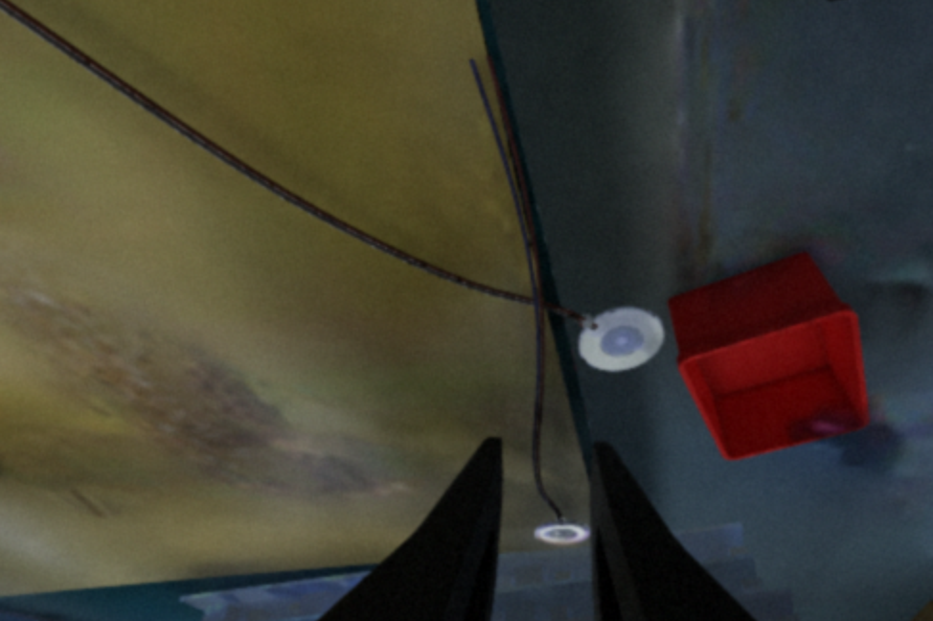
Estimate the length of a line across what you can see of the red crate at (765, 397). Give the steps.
True size: about 32.3 cm
Edges: (682, 378), (860, 334)
Size in pixels = sqrt((860 - 682)^2 + (378 - 334)^2) = 183 px
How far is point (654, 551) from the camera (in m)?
0.067
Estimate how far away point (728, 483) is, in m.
1.734
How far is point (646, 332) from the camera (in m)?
0.097
